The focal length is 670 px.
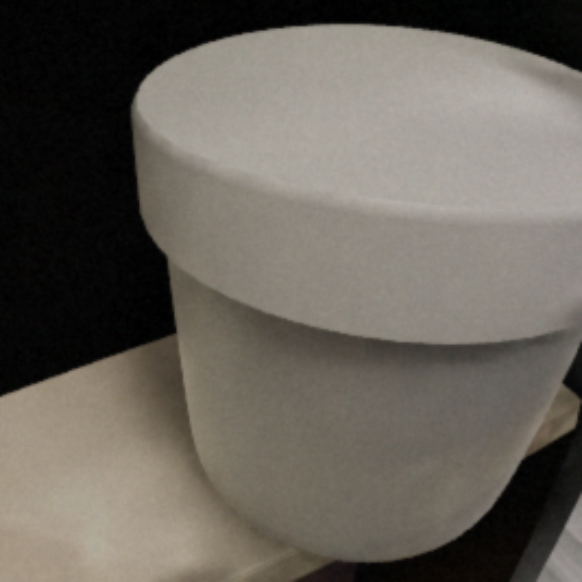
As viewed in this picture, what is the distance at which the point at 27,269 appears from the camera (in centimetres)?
9.6

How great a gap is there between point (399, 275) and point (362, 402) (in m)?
0.014

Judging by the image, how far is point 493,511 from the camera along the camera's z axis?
12.3 centimetres

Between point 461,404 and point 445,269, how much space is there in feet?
0.052

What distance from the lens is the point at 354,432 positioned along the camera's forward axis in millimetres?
57

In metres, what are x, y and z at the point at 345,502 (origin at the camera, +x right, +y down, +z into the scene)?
(0.005, 0.020, 0.063)

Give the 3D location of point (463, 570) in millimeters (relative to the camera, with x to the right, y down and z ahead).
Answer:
(39, 61, 138)

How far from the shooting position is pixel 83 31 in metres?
0.083

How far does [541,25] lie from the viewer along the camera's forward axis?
8.4 cm

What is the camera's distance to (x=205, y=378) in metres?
0.066

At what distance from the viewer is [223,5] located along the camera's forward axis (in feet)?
0.300

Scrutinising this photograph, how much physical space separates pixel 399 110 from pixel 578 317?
2.3cm

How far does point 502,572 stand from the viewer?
0.410 feet

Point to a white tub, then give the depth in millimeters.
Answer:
(393, 256), 44 millimeters
